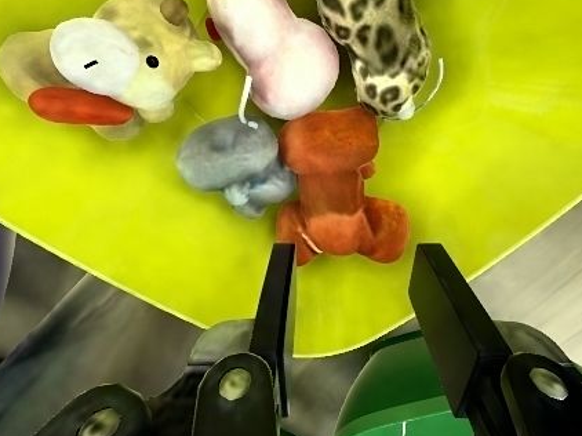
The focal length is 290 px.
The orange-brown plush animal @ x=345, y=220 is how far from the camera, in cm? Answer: The camera is 13.0 cm from the orange-brown plush animal @ x=345, y=220.
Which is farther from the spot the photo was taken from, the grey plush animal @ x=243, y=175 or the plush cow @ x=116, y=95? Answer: The grey plush animal is deeper.
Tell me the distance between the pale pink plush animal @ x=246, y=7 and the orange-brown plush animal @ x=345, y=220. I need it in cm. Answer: My estimate is 9.1 cm.
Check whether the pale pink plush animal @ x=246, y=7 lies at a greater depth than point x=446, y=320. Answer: Yep
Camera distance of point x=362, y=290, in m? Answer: Depth: 0.150 m.
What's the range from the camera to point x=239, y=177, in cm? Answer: Around 12.8 cm.
